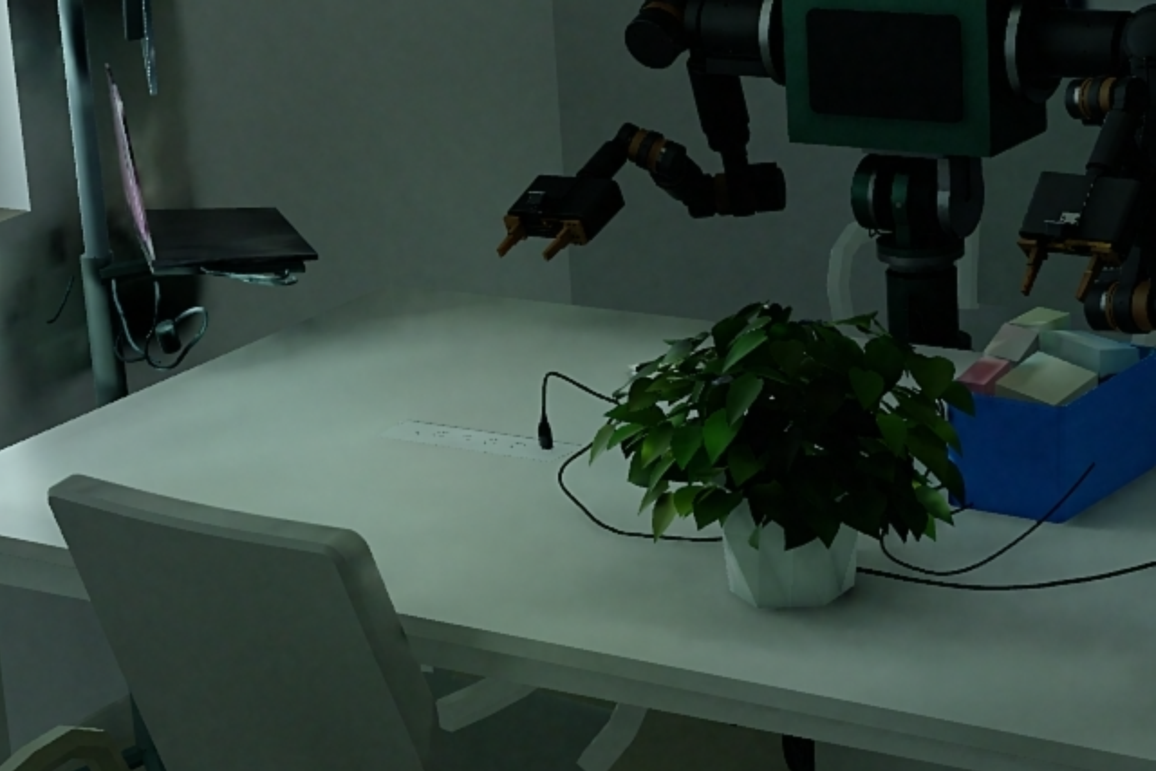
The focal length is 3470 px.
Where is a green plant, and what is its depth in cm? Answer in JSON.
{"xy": [806, 555], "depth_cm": 383.4}
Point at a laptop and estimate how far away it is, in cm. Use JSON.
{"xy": [176, 228], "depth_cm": 520.2}
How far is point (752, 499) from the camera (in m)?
3.748
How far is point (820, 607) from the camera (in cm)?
386.2
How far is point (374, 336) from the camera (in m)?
5.045
